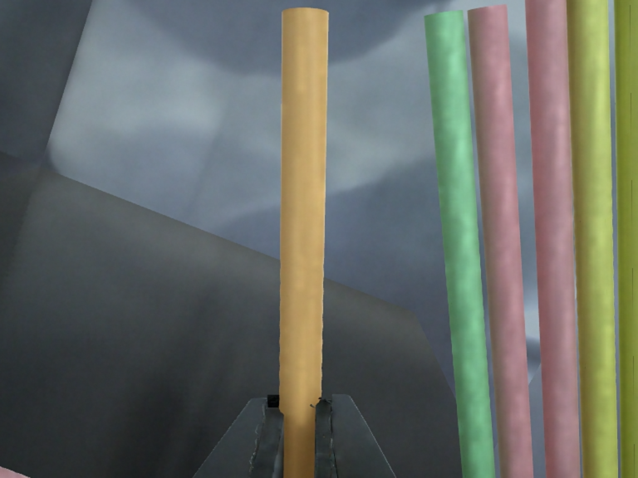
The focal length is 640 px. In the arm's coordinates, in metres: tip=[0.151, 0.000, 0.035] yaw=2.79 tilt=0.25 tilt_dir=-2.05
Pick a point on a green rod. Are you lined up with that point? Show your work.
Green rod: pixel (440, 37)
Where the gripper would land: (301, 372)
Offset right in the picture ≈ 0.020 m
Offset up in the picture ≈ 0.058 m
Picture right, in the arm's axes = (cos(yaw), sin(yaw)) = (cos(2.79), sin(2.79)) = (-0.939, 0.344)
Picture up, in the arm's axes = (-sin(yaw), cos(yaw)) = (-0.344, -0.939)
Move = offset right × picture right + offset up × picture up = 0.020 × (-0.939, 0.344) + 0.058 × (-0.344, -0.939) = (-0.039, -0.048) m
Goal = tip + move = (0.151, 0.000) + (-0.039, -0.048) = (0.112, -0.048) m
Length of the move = √((-0.039)² + (-0.048)²) = 0.062 m
Lined up (within 0.02 m)? 0.062 ≥ 0.02, so no
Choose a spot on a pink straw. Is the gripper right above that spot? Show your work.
Pink straw: pixel (552, 168)
Where the gripper would land: (301, 372)
Offset right in the picture ≈ 0.039 m
Offset up in the picture ≈ 0.038 m
Picture right, in the arm's axes = (cos(yaw), sin(yaw)) = (cos(2.79), sin(2.79)) = (-0.939, 0.344)
Picture up, in the arm's axes = (-sin(yaw), cos(yaw)) = (-0.344, -0.939)
Move = offset right × picture right + offset up × picture up = 0.039 × (-0.939, 0.344) + 0.038 × (-0.344, -0.939) = (-0.050, -0.022) m
Goal = tip + move = (0.151, 0.000) + (-0.050, -0.022) = (0.101, -0.022) m
Length of the move = √((-0.050)² + (-0.022)²) = 0.055 m
Lined up (within 0.02 m)? 0.055 ≥ 0.02, so no
